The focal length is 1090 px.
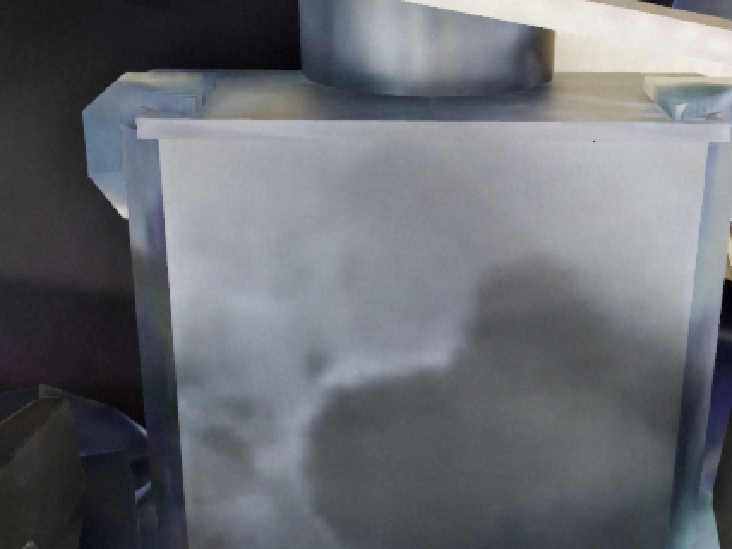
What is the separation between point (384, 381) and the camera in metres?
0.108

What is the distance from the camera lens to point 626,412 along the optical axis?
0.358 ft

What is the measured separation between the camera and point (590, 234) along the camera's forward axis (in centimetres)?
10.2

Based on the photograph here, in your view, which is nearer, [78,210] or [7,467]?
[7,467]

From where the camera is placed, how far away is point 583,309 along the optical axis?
0.345 feet

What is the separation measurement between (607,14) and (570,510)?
0.166 ft

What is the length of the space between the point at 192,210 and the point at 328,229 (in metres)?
0.013

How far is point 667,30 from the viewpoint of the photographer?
0.315 feet

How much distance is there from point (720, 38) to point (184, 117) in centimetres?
4.9

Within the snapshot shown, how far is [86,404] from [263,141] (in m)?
0.047

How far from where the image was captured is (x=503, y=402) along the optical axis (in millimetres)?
109

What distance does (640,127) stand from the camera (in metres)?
0.098

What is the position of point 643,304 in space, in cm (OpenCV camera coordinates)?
(2.7, 0.3, 10.5)

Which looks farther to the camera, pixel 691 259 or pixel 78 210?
pixel 78 210

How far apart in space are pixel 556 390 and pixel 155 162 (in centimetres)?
4.5

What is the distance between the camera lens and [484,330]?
0.348ft

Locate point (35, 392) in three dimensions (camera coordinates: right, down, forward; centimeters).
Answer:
(-3.9, 1.4, 13.3)

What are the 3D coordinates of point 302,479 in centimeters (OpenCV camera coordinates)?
(-0.6, 2.1, 11.3)

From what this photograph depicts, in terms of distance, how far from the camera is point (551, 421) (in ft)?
0.359

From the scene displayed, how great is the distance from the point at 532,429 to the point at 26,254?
0.205 feet
